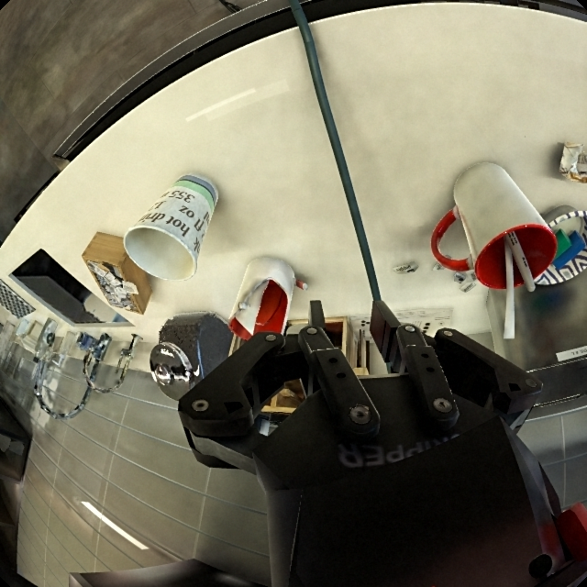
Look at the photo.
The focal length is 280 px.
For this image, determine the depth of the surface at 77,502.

602 millimeters or so.

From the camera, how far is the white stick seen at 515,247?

215 millimeters or so.

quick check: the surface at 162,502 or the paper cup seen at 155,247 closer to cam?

The paper cup seen at 155,247.

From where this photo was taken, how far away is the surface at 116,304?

Close to 512 millimeters.

